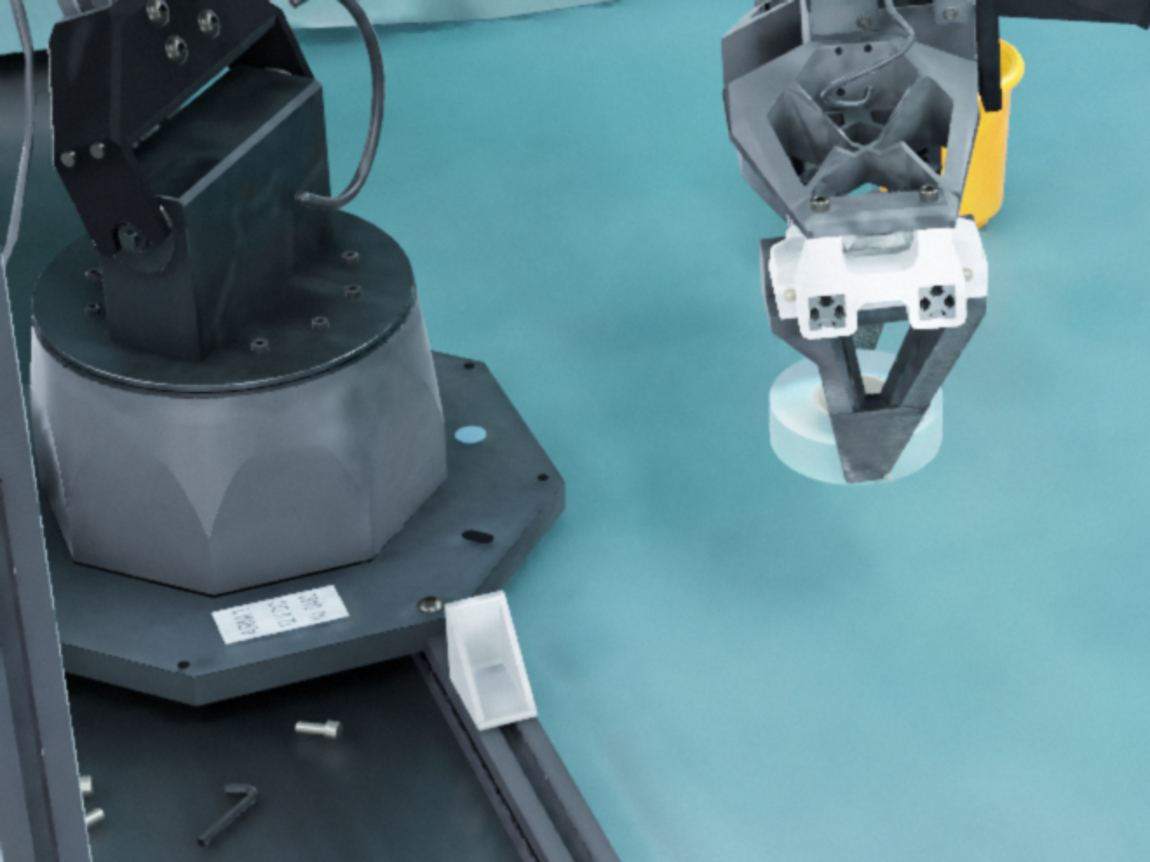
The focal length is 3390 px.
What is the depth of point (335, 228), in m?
1.13
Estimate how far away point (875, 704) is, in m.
1.07
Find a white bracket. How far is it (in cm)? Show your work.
Position in the image: (504, 690)
Edges: (467, 599), (501, 724)
Apparent span = √((501 − 467)² + (724 − 599)²) = 130 px
Actual span ≈ 4.0 cm
Depth = focal length × actual span / apparent span = 3390 × 4.0 / 130 = 104.3 cm
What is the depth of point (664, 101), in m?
1.42
